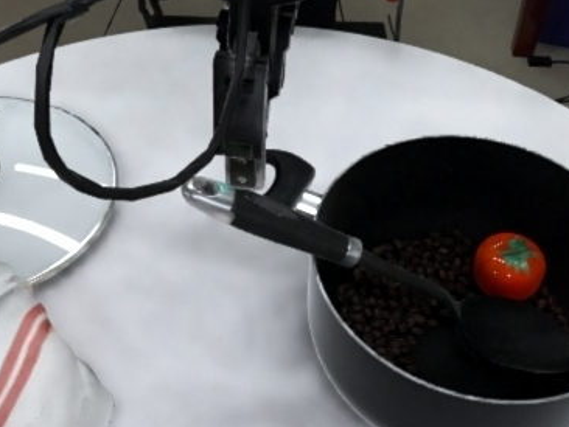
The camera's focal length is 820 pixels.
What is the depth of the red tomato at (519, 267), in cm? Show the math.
Real size ≈ 5.8 cm
Edge pixels: (474, 258), (545, 272)
Size in pixels = √((545 - 474)² + (272 - 258)²) = 72 px
Depth = focal length × real size / size in pixels = 820 × 5.8 / 72 = 66.1 cm
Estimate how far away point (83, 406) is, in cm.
56.9
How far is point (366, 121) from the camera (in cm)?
83.5
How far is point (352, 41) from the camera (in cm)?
93.5
